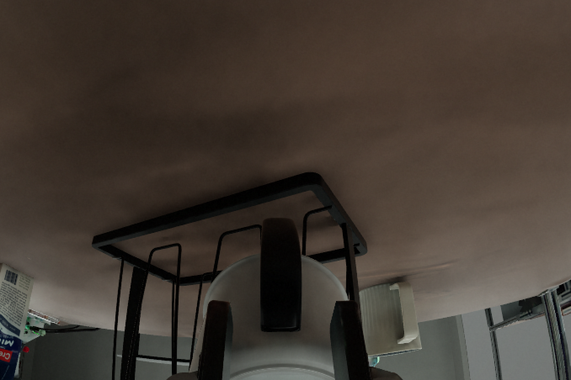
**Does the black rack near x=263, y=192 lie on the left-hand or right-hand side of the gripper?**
Pretty sure it's left.

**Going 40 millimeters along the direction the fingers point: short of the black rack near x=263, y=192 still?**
Yes

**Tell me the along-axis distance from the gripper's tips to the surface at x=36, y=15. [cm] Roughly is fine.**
The surface at x=36, y=15: 5 centimeters.

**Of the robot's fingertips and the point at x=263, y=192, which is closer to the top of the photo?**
The point at x=263, y=192 is nearer the top of the photo than the robot's fingertips.

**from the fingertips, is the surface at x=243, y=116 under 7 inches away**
Yes

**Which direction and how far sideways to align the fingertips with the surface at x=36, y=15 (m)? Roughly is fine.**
0.10 meters to the left, roughly.

